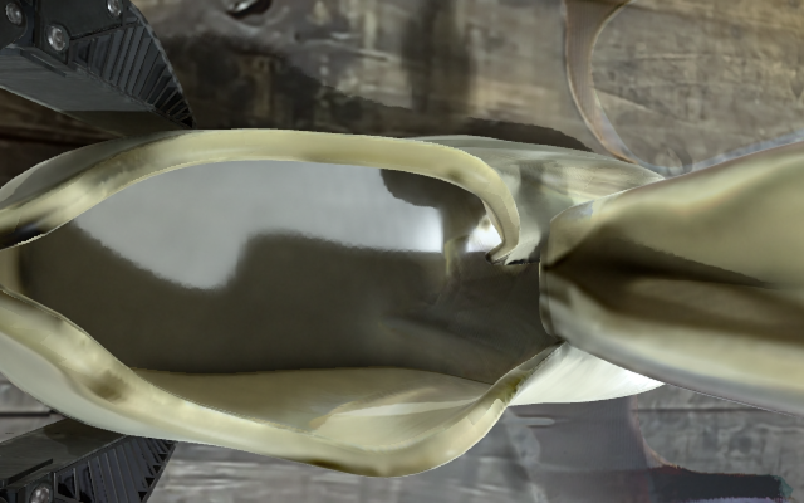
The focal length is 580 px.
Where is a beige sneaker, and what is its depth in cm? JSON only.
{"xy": [675, 281], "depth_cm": 16.8}
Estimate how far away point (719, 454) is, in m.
0.293
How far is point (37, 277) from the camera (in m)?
0.194
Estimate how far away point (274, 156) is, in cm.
14.6
